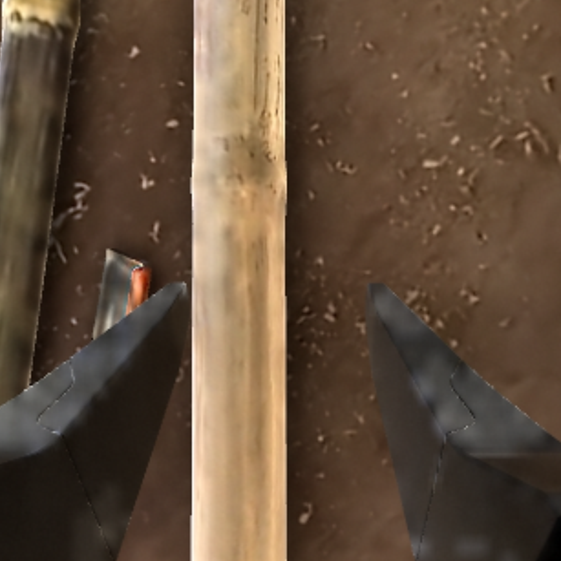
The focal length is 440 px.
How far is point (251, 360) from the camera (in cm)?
14.7
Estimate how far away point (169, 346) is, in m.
0.099
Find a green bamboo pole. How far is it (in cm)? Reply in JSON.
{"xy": [30, 183], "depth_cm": 18.1}
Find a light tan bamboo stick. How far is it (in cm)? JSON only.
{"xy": [253, 0], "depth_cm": 15.1}
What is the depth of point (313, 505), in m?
0.175
